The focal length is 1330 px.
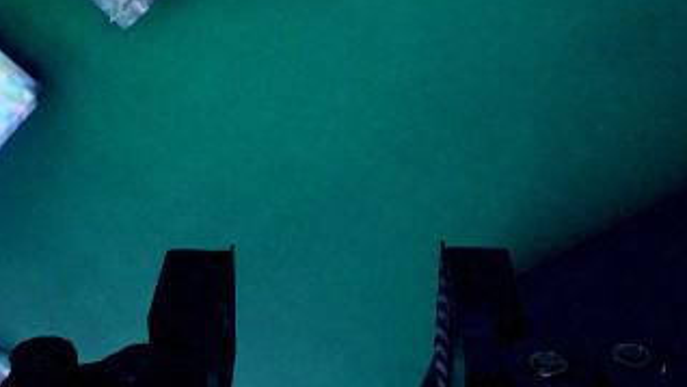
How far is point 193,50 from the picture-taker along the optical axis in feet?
1.33

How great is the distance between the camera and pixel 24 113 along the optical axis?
424 mm

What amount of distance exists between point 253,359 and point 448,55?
0.568 ft

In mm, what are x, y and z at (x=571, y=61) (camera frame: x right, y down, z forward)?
(61, -35, 358)

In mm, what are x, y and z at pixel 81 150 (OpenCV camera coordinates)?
(-90, -15, 456)

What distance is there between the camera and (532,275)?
397mm

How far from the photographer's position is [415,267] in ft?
1.42

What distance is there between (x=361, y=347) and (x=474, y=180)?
97 millimetres

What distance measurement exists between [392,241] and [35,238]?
0.486ft

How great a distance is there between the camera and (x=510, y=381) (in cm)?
14.6

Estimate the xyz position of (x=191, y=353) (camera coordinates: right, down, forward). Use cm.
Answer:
(-1.7, 1.8, 15.0)

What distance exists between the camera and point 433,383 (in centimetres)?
38.1

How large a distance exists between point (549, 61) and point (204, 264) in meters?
0.21

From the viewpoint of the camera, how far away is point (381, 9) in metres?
0.37

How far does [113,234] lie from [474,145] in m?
0.15

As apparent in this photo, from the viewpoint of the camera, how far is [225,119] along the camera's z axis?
421mm

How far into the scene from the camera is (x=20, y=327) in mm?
542
